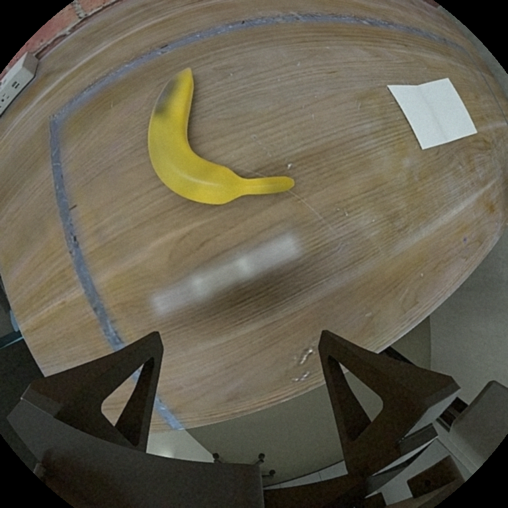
In the gripper's own coordinates, how far up or down is the folded white paper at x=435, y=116 from its approach axis?
Answer: Up: 21.5 cm.
how far should the hand go to the side and up or down to be in front of the surface at x=350, y=249
Answer: Right: 11.0 cm / up: 1.9 cm.
what correction lines the end effector up with the surface at x=375, y=194? horizontal and vertical
Answer: Right: 14.4 cm / up: 7.6 cm.
Determine the left-right offset of the folded white paper from the fingertips.
Answer: Right: 29.2 cm.
Find the distance between the folded white paper and the camera.
Answer: 19.2 cm.
